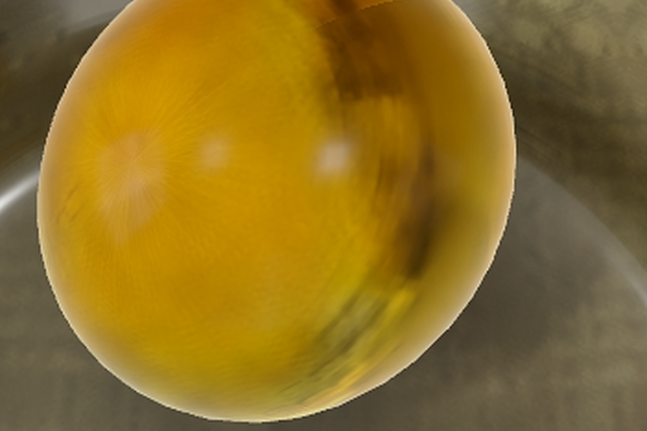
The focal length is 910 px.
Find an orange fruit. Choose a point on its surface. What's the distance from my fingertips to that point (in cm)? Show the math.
Where the fingertips would meet: at (248, 317), depth ~ 10.3 cm
Orange fruit: at (325, 196), depth ~ 11.7 cm
Ahead = object depth - fingertip depth = 11.7 - 10.3 = 1.4 cm
Right of the fingertips ~ 0.9 cm
Down from the fingertips ~ -1.2 cm
Total distance = sqrt(ahead**2 + right**2 + down**2) = sqrt(1.4**2 + 0.9**2 + (-1.2)**2) = 2.1 cm
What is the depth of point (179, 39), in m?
0.125
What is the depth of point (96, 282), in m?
0.127
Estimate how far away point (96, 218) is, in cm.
12.5
